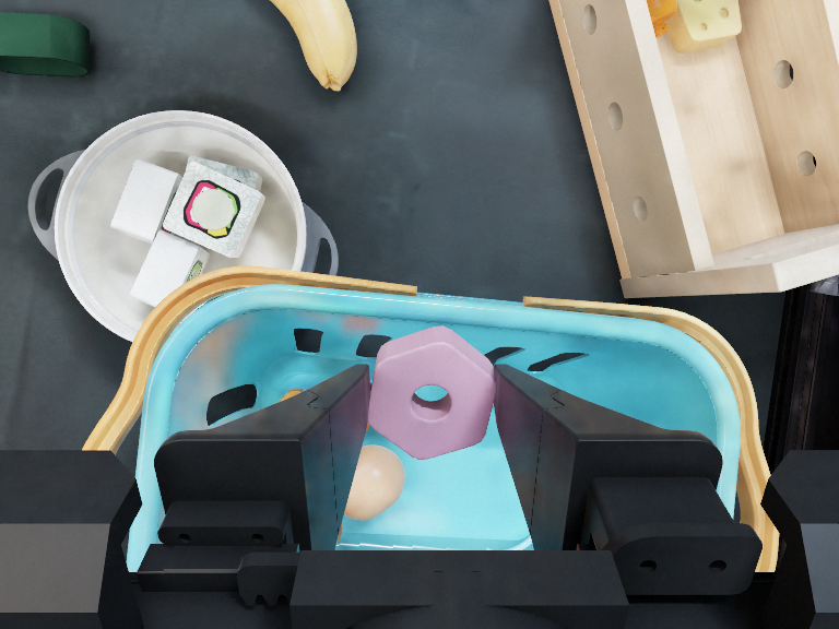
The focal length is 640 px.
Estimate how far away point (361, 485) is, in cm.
34.0
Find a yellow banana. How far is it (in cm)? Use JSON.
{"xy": [330, 67], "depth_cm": 35.1}
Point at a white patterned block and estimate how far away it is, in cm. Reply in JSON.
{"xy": [214, 203], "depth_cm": 31.8}
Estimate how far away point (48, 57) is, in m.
0.326
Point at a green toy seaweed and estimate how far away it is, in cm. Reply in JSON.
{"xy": [67, 54], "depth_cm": 33.0}
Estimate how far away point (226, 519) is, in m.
0.124
